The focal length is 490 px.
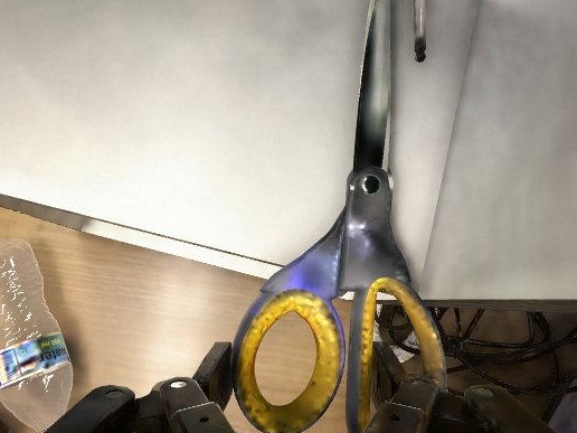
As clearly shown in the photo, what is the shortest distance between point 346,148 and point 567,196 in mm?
124

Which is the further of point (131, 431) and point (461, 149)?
point (461, 149)

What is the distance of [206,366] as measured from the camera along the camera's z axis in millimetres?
172

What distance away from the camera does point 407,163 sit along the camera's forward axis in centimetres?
21.1

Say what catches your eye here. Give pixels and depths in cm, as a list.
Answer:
- hex key (421, 34): 21.5 cm
- clear plastic bottle (43, 380): 44.9 cm

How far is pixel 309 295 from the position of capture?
188 millimetres

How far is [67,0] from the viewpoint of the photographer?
0.230m

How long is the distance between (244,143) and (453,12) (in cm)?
11.4

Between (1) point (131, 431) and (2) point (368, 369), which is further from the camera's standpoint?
(2) point (368, 369)

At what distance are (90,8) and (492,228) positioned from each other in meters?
0.203

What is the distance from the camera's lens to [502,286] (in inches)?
4.58

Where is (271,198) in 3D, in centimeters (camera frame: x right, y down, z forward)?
(-0.7, -0.8, 21.0)

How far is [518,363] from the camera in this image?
49.1 centimetres

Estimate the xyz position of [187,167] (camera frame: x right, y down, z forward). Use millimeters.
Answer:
(-44, -21, 213)

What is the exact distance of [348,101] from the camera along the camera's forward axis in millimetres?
217

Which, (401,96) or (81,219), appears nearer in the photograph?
(401,96)

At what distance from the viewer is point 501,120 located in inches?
5.84

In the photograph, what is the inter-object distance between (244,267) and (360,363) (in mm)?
330
